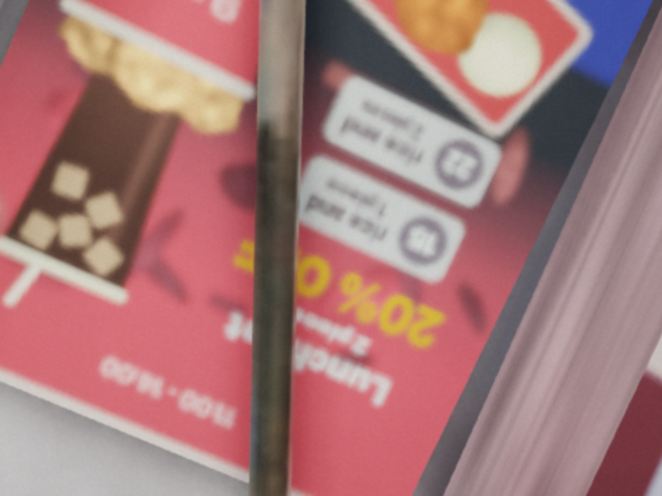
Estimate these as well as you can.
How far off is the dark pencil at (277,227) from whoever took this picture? That's 15.7 cm.
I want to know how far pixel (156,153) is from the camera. 15.8 cm, roughly.
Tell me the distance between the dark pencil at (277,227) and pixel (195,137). roughly 2.3 cm
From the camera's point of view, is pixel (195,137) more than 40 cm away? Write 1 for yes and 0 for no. 0
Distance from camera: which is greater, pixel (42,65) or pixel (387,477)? I think pixel (387,477).
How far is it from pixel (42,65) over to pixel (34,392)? Somewhere around 6.2 cm.
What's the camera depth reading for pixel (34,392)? Its depth is about 16.4 cm.
